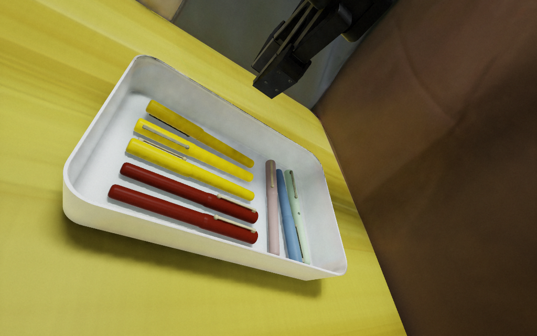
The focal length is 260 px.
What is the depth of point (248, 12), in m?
0.464
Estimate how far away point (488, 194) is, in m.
0.353
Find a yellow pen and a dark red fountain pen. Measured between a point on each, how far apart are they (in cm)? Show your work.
Yellow pen: pixel (245, 161), depth ≈ 33.3 cm
Dark red fountain pen: pixel (120, 194), depth ≈ 20.3 cm
Offset in the image plane ≈ 9.0 cm
Depth offset = 33.3 - 20.3 = 13.0 cm
Straight-line distance = sqrt(offset in the image plane^2 + depth offset^2) = sqrt(9.0^2 + 13.0^2) = 15.8 cm
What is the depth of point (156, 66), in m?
0.277
